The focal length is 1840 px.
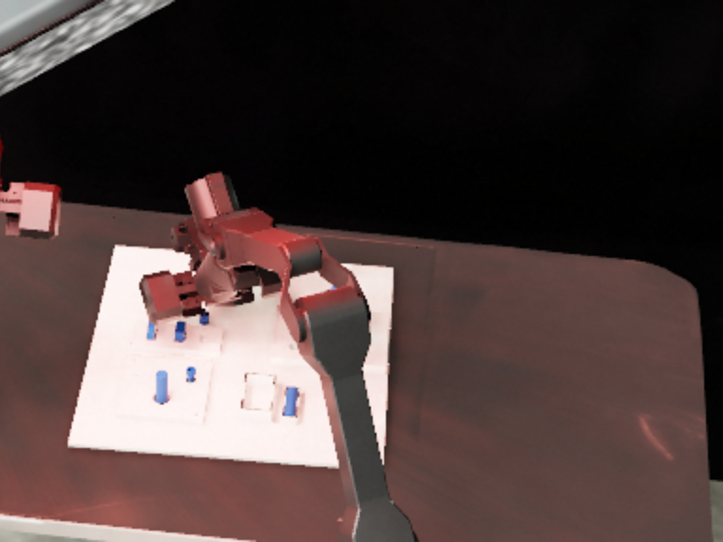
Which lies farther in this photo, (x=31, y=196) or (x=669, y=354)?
(x=669, y=354)

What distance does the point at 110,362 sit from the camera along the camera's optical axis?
2348mm

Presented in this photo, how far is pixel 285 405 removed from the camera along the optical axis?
2.29 metres

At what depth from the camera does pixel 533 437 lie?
2302mm

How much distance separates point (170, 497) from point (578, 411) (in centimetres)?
53.7

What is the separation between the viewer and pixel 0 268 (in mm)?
2487

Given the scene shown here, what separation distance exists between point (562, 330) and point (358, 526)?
1.993ft

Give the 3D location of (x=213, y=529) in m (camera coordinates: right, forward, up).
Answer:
(-0.173, 2.149, -0.303)

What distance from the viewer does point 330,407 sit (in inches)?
77.46

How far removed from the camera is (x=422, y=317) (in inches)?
97.05

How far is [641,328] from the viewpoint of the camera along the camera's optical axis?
2.48 meters

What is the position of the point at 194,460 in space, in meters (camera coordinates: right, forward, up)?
(-0.203, 2.234, -0.230)

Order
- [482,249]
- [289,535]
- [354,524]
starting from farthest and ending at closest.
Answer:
1. [482,249]
2. [289,535]
3. [354,524]

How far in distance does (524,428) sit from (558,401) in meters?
0.07

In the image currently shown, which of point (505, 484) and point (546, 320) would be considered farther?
point (546, 320)

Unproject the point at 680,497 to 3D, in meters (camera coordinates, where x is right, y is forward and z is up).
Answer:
(0.388, 2.238, -0.276)

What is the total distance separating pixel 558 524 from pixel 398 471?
0.20 m

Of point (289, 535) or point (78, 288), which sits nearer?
point (289, 535)

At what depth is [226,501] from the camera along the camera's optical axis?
7.168 feet

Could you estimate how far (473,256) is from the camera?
257.1 cm

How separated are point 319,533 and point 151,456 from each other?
9.26 inches

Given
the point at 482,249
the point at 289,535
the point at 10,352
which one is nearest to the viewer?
the point at 289,535

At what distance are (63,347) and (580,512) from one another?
697mm
